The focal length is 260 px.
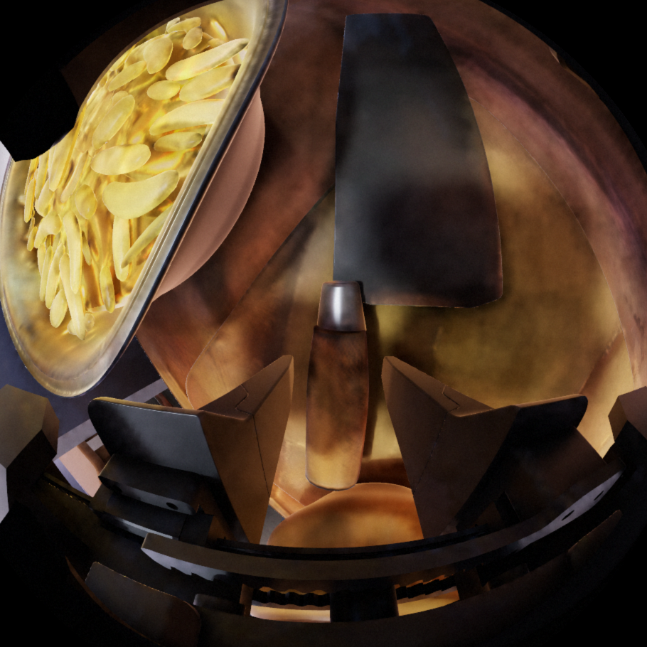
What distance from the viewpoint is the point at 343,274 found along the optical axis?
0.102 metres

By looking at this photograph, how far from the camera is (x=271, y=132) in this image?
5.08 inches

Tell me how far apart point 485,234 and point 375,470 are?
0.136 m

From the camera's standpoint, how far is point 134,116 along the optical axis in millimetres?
80

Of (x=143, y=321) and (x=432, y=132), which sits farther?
(x=143, y=321)

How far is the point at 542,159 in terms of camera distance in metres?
0.099

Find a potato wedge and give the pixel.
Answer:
[151,190]

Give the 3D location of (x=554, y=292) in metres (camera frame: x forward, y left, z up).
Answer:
(0.095, -0.116, 0.018)

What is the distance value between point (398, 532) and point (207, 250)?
0.160 metres

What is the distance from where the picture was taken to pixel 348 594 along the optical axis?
0.026 metres

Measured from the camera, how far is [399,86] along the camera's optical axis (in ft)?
0.272

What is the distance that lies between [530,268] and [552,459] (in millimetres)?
99

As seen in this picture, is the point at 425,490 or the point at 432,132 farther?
the point at 432,132

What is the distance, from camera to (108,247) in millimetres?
96

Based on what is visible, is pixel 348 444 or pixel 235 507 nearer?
pixel 235 507

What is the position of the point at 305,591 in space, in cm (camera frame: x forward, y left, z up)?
(2.4, 0.2, -4.0)

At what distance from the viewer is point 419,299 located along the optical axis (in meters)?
0.101

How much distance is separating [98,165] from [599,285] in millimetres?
250

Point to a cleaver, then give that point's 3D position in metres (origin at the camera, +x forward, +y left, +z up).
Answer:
[402,80], at (0.082, -0.038, 0.114)
